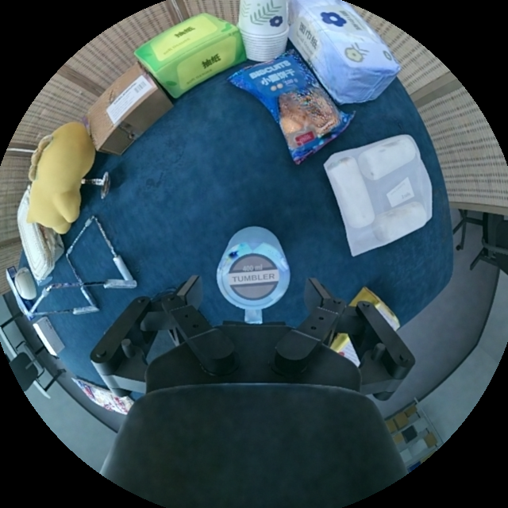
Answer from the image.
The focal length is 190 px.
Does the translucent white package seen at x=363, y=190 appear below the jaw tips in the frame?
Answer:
No.
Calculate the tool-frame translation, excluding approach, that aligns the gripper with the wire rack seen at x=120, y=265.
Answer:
Left by 0.223 meters and down by 0.019 meters.
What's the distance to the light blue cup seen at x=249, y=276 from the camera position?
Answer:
Approximately 0.164 meters.
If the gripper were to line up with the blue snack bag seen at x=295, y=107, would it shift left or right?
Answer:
Right.
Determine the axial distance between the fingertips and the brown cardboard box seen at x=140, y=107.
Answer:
Approximately 0.059 meters.
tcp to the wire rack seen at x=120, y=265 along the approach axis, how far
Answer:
Approximately 0.098 meters.
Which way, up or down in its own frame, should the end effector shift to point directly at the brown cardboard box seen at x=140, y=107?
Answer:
Up.
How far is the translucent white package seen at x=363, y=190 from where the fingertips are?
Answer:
Approximately 0.178 meters.
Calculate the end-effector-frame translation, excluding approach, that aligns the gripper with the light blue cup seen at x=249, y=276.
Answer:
Left by 0.004 meters and up by 0.003 meters.
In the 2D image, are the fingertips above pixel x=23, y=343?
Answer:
Yes.
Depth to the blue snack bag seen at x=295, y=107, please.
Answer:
Approximately 0.167 meters.
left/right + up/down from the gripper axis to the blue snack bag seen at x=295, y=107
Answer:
Right by 0.049 meters and up by 0.189 meters.
